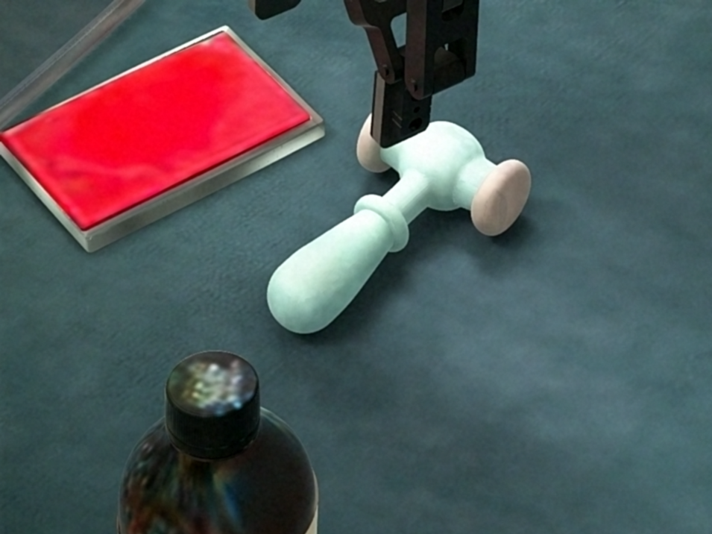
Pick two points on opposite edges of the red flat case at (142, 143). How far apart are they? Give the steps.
Physical size ≈ 12.3 cm
Edges: (37, 196), (279, 76)
Size in the image = √((279 − 37)² + (196 − 76)²) = 270 px
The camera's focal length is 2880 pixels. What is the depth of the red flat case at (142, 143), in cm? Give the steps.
Distance = focal length × physical size / size in the image = 2880 × 12.3 / 270 = 131.2 cm
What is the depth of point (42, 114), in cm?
125.4
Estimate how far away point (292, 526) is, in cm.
94.1
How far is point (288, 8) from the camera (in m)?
1.165
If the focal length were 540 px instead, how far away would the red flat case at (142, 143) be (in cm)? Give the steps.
Distance = focal length × physical size / size in the image = 540 × 12.3 / 270 = 24.6 cm
